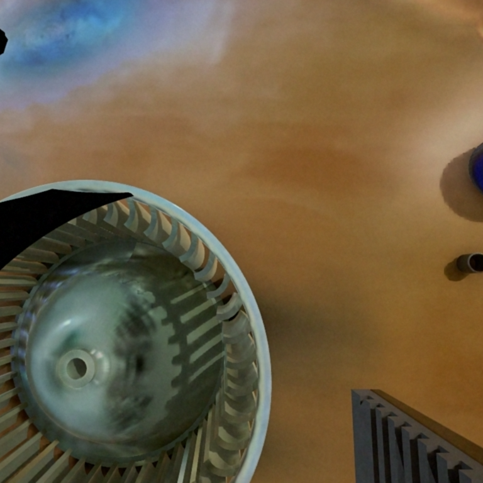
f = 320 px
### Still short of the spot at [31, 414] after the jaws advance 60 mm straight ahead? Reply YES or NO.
YES

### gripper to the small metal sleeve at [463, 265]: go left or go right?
Right for the small metal sleeve at [463, 265].

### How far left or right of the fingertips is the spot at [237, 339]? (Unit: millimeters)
Roughly 19 mm right.

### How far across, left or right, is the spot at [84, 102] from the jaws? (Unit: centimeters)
Just about 7.0 cm left.

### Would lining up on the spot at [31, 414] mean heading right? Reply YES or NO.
NO

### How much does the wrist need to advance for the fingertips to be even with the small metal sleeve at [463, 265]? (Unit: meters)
Something like 0.094 m.

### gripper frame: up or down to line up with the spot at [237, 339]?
Shift up.

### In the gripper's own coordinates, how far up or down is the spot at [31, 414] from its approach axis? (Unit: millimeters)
You'd move 40 mm down.

